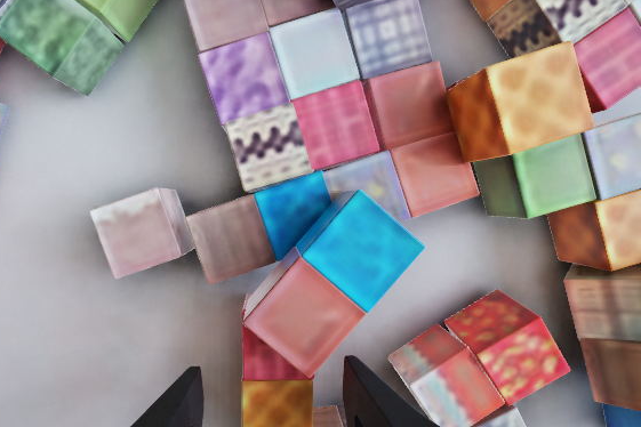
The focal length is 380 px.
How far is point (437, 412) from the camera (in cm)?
10.8
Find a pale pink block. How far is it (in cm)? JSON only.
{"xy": [131, 222], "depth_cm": 10.5}
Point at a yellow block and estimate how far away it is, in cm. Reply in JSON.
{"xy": [535, 104], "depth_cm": 8.4}
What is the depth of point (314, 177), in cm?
10.5
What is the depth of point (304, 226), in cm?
10.6
